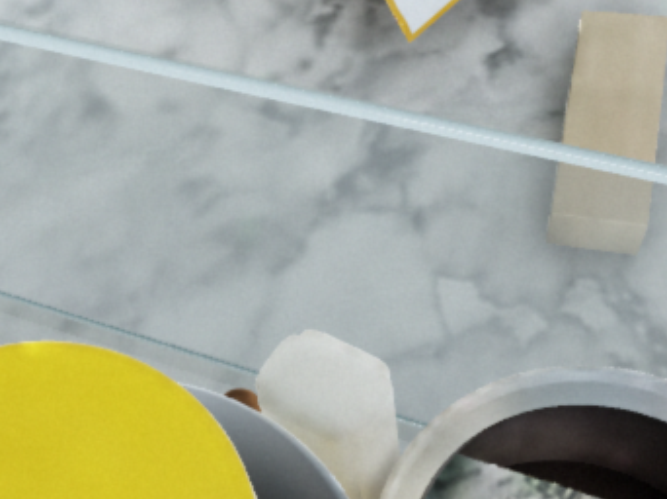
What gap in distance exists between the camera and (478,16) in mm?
368

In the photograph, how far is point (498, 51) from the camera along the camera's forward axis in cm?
36.0

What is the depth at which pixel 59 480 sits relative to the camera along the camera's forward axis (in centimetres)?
11.6

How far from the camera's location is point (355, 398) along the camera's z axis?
7.53 inches

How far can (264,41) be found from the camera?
370mm
